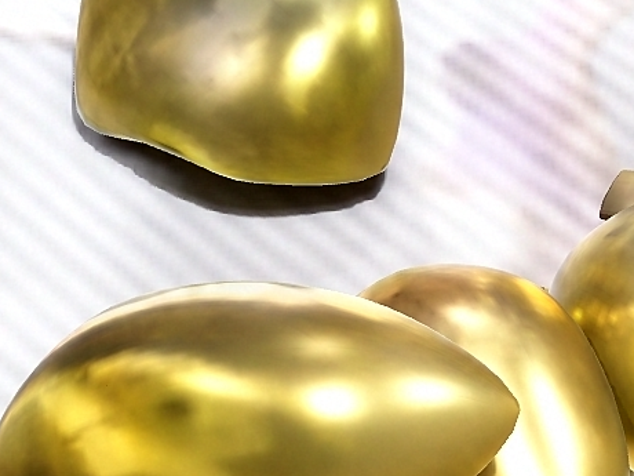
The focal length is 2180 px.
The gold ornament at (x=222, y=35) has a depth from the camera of 18 in.
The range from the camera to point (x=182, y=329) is 13 in.
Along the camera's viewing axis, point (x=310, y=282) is 18 in out.
